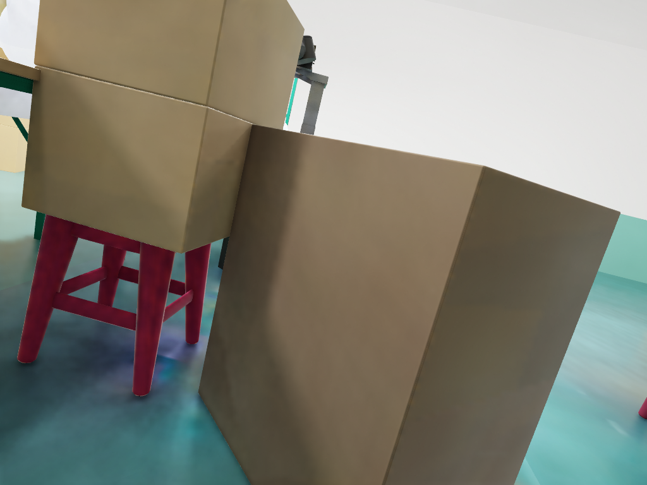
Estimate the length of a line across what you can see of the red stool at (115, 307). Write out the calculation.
Real size: about 48.6 cm
Endpoints: (30, 290), (200, 324)
Size in pixels = sqrt((200 - 30)^2 + (324 - 290)^2) = 173 px
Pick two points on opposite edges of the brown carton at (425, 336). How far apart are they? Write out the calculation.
Real size: about 78.0 cm
Endpoints: (217, 294), (561, 364)
Size in pixels = sqrt((561 - 217)^2 + (364 - 294)^2) = 351 px
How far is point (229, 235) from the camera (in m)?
1.051
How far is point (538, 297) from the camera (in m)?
0.693
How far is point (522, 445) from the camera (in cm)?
86.7
